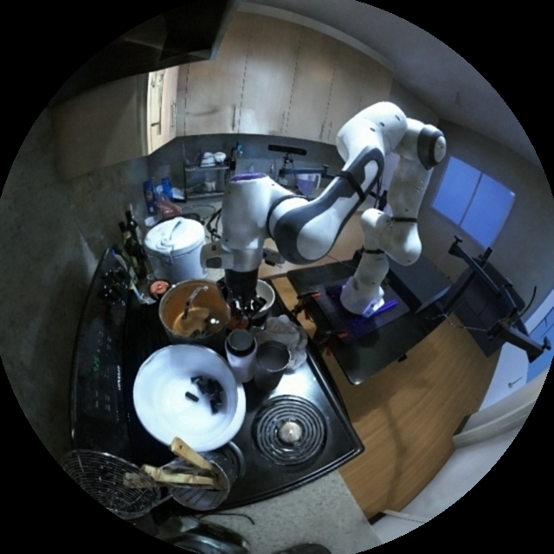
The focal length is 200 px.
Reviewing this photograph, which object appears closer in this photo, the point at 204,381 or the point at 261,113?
the point at 204,381

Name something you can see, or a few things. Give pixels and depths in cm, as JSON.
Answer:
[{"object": "steel tumbler", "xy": [270, 362], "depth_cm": 52.8}, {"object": "wooden spatula", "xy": [193, 459], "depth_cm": 20.3}, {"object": "large white bowl", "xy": [187, 423], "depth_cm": 40.6}]

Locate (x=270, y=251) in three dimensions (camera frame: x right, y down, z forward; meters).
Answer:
(-0.015, -0.058, 0.450)

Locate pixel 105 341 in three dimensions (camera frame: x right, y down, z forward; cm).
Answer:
(-40.9, 15.4, 32.9)

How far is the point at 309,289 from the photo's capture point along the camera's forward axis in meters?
0.868

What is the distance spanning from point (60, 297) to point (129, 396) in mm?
313

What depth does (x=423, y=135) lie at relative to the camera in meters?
0.266

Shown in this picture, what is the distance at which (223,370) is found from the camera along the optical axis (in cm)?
46.2

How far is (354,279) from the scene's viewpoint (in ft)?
2.361

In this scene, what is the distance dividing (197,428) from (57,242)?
627mm

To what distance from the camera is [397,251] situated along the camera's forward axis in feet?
1.677

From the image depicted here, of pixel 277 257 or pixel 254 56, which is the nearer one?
pixel 277 257

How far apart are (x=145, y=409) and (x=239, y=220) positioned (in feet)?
1.638

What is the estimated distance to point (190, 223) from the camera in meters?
0.760

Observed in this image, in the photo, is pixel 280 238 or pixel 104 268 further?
pixel 104 268

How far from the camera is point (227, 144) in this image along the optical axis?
5.022 ft

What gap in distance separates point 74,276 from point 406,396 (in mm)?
2238

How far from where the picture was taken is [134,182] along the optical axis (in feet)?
3.241
